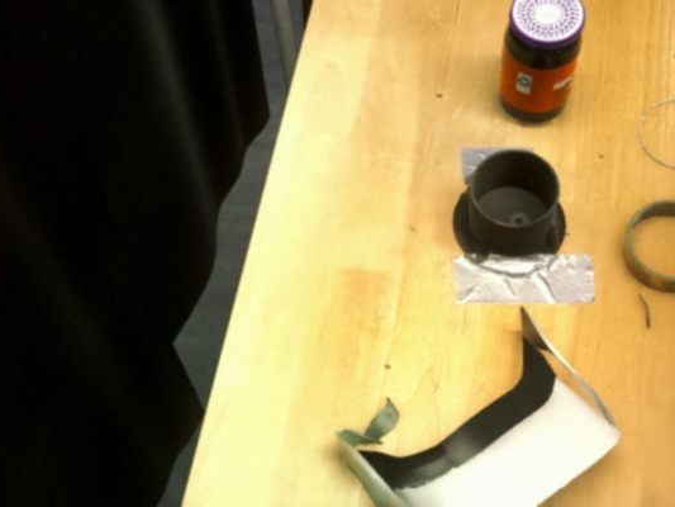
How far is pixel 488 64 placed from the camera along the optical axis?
1136mm

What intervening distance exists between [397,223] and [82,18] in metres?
0.466

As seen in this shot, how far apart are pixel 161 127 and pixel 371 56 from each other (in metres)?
0.520

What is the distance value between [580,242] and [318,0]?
38.1cm

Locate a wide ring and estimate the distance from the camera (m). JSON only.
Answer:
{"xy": [666, 207], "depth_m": 1.035}

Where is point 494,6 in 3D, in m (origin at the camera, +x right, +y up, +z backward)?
(0.163, 0.256, -1.167)

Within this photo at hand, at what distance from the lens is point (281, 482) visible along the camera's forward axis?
3.131ft

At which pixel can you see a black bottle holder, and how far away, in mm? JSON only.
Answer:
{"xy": [523, 174], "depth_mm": 1041}

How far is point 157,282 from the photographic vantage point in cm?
176.9

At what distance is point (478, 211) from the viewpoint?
988mm

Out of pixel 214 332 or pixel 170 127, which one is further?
pixel 214 332

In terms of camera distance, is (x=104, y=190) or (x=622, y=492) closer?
(x=622, y=492)

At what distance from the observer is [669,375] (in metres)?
0.981

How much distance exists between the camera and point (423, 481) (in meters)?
0.892

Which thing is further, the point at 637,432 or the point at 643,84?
the point at 643,84

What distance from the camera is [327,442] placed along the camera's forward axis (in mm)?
968

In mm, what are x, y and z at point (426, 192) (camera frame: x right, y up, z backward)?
(85, 59, -1073)

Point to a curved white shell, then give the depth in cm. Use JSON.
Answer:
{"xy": [536, 453], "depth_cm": 87.3}

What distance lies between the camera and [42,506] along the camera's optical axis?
54.15 inches

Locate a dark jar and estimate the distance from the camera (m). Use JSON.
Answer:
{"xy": [546, 71], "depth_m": 1.017}

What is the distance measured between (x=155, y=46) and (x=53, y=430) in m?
0.526
